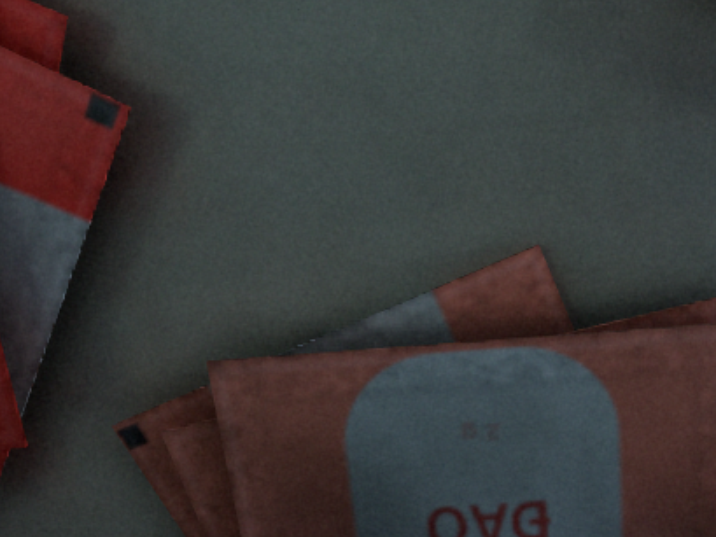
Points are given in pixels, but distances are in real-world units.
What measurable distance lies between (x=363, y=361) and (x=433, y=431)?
12 mm

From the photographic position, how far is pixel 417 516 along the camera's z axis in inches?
3.48

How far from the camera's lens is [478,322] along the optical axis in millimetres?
94

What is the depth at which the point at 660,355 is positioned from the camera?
3.14 inches

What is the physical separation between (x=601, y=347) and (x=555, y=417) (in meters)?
0.010

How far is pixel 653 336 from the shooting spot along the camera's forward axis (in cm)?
7.9

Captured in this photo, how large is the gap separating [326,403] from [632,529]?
0.139 ft

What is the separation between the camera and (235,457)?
9.1cm

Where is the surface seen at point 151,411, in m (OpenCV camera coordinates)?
(-0.028, 0.020, 0.103)

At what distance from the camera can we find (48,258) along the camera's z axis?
0.305 feet

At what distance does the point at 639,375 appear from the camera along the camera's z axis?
8.1cm

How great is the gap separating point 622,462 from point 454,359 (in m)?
0.025

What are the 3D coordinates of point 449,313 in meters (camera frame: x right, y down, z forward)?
(0.013, 0.006, 0.094)

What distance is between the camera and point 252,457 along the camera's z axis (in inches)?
3.58

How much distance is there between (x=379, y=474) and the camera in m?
0.088

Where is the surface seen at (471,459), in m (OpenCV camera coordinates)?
(0.014, 0.024, 0.086)
